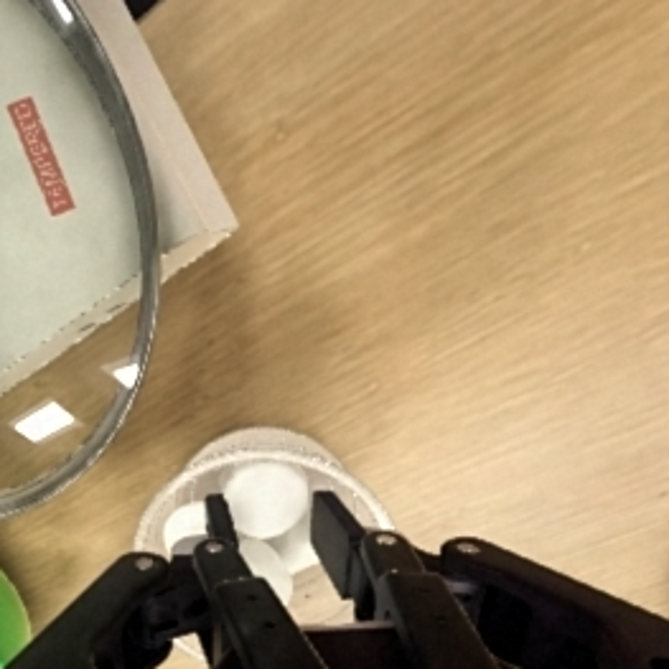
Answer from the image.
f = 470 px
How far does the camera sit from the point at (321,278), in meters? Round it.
Approximately 0.20 m.
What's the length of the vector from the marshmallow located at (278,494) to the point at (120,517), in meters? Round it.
The distance is about 0.10 m.
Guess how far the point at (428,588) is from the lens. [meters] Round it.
Its depth is about 0.09 m.
